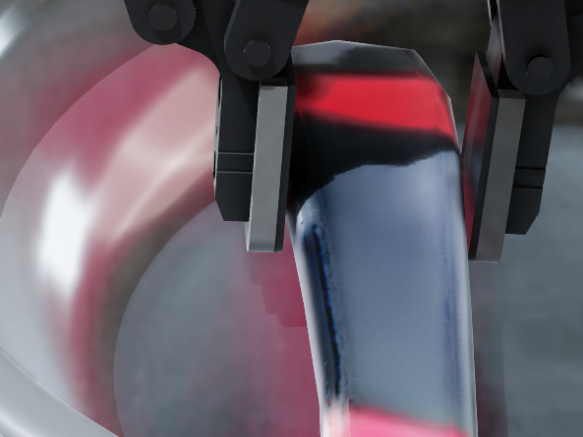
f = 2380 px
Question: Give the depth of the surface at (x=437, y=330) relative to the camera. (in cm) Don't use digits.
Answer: forty-three centimetres

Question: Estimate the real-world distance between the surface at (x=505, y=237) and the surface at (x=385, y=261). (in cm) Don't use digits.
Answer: six centimetres

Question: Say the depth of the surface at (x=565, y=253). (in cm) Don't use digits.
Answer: fifty centimetres

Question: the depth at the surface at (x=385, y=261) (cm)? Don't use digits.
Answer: forty-five centimetres

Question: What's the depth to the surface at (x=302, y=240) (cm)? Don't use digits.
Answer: forty-six centimetres

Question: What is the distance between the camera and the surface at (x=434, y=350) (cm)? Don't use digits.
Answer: forty-three centimetres

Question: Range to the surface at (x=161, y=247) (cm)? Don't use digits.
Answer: fifty centimetres

